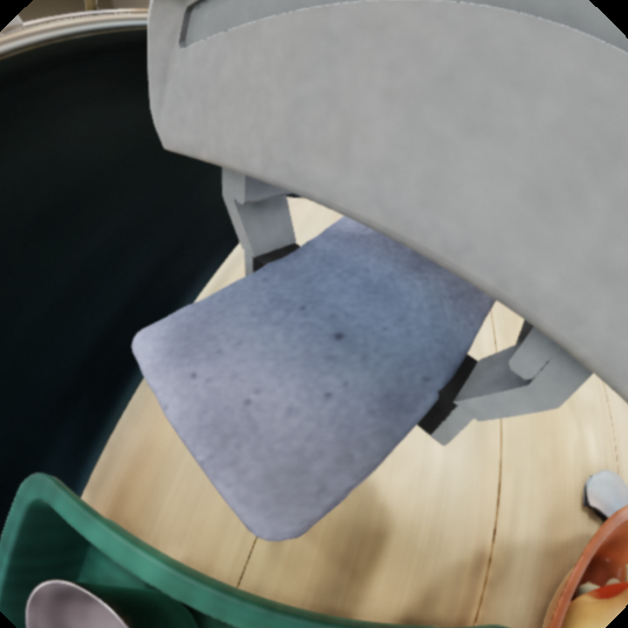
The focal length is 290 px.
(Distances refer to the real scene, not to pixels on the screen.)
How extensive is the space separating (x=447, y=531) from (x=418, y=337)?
163mm

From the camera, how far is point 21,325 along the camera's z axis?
225mm

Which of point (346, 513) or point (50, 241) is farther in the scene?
point (50, 241)

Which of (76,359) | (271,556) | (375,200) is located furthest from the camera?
(76,359)

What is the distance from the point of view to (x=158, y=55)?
6.3 cm

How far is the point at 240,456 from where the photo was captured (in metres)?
0.050

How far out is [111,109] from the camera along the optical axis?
27.9cm

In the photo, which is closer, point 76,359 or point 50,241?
point 50,241

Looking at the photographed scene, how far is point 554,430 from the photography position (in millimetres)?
176

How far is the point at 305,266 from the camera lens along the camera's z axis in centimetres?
8.6

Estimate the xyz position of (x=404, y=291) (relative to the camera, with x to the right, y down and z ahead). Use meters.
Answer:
(0.025, -0.006, 0.078)

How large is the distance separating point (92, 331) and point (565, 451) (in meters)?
0.581

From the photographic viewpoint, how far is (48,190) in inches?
9.03

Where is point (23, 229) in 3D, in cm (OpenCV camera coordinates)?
(-33.4, -10.1, 20.9)

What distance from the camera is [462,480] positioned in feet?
0.529

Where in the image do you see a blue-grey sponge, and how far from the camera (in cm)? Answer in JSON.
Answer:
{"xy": [368, 309], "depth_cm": 7.3}

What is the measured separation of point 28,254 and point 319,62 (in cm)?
38.7

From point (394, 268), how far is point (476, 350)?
7.80 inches
